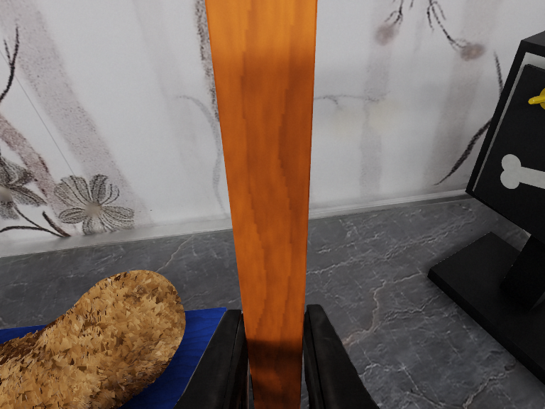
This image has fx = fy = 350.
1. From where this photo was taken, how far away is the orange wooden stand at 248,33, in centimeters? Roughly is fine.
Approx. 4 centimeters
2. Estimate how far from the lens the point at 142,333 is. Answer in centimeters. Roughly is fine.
Approx. 19 centimeters
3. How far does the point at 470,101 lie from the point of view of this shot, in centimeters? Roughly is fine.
Approx. 41 centimeters
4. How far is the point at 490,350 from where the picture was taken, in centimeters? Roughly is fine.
Approx. 31 centimeters
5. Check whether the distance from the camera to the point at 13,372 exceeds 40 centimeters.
No
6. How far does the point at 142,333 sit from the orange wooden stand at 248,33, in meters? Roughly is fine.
Approx. 0.18 meters
